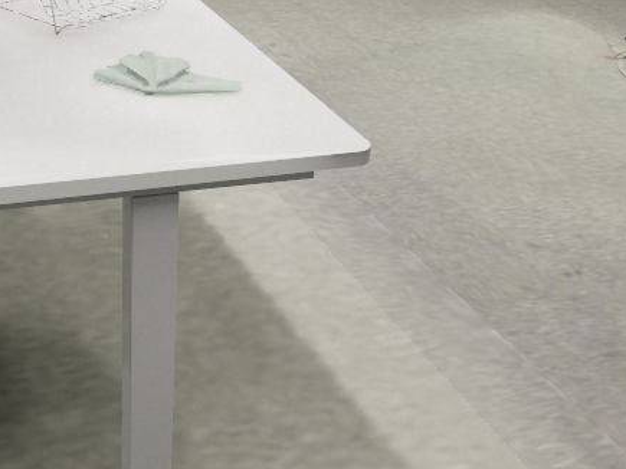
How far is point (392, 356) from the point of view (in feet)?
8.505

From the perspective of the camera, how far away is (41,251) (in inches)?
114.42

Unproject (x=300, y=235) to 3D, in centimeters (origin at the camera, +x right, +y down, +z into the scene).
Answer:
(-3.5, 0.2, 310.3)

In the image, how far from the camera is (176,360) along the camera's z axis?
2.513 meters

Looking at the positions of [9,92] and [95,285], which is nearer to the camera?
[9,92]

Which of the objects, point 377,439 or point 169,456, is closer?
point 169,456

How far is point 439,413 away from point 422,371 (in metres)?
0.161

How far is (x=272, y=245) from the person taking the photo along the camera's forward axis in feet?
9.963

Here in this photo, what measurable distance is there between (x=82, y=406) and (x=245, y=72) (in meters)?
0.814

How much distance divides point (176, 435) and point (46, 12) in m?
0.857

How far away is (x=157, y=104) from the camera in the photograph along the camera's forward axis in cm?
180.5

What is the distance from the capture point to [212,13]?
89.56 inches

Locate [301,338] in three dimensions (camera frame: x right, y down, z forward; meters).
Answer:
(-0.026, 0.246, 2.630)

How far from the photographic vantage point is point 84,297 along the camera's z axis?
272.3cm

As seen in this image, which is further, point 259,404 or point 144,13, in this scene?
point 259,404

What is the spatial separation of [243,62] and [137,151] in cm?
45.6

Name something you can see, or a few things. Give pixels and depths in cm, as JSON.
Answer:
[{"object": "light green cloth", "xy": [137, 71], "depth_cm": 188.3}]

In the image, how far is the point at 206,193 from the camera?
3290mm
